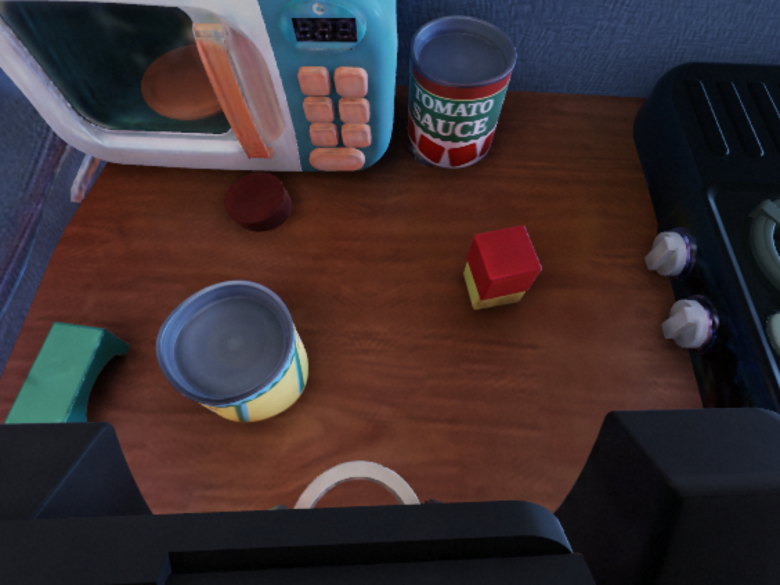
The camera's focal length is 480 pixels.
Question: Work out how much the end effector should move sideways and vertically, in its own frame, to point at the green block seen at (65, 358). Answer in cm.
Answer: Move the gripper 15.4 centimeters to the left and 2.2 centimeters down.

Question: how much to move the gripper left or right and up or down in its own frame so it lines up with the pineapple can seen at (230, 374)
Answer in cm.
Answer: The in-plane displacement from the gripper axis to the pineapple can seen at (230, 374) amounts to 6.2 centimeters to the left and 1.9 centimeters down.

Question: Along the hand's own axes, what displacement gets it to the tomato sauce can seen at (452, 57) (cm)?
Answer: Measured from the fingertips in the gripper's frame, the tomato sauce can seen at (452, 57) lies 7.0 centimeters to the right, 12.9 centimeters up and 23.7 centimeters forward.

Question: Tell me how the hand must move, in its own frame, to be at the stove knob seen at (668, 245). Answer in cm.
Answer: The hand-frame displacement from the fingertips to the stove knob seen at (668, 245) is 19.8 centimeters to the right, 1.9 centimeters up and 16.3 centimeters forward.

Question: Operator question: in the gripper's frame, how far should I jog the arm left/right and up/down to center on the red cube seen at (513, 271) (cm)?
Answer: The sideways and vertical offset from the gripper's axis to the red cube seen at (513, 271) is 8.7 centimeters to the right and 2.0 centimeters up.

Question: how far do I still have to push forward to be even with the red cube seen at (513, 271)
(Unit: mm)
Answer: Roughly 127 millimeters ahead of the tips.

